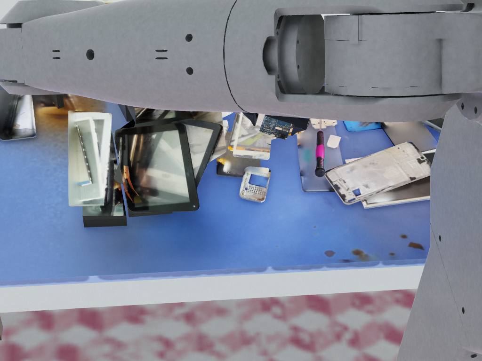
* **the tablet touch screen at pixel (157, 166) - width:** 0.1 m.
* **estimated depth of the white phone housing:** 1.5 m.
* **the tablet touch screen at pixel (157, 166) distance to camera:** 1.5 m.
